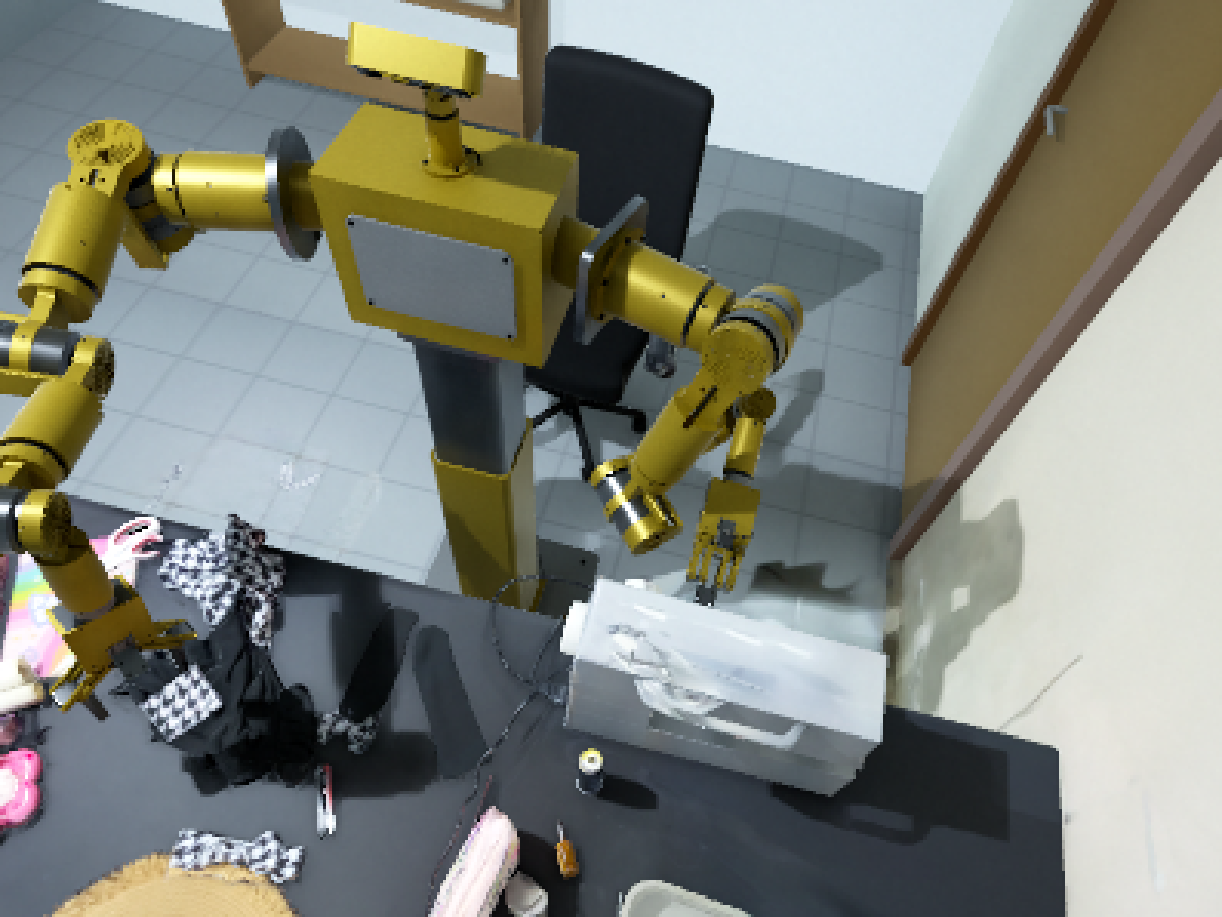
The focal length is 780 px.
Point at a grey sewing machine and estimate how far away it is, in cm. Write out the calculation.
Position in the image: (823, 736)
Endpoints: (563, 642), (883, 725)
Span in pixels = √((883 - 563)² + (725 - 642)²) = 331 px
Real span ≈ 41.2 cm
Distance from the camera = focal length × real span / span in pixels = 780 × 41.2 / 331 = 97.1 cm
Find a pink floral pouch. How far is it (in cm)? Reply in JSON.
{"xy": [487, 863], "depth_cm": 95.4}
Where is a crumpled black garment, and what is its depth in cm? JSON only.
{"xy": [250, 712], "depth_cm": 115.2}
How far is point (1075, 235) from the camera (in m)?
1.675
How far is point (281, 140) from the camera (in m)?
1.034
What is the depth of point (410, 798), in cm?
111.8
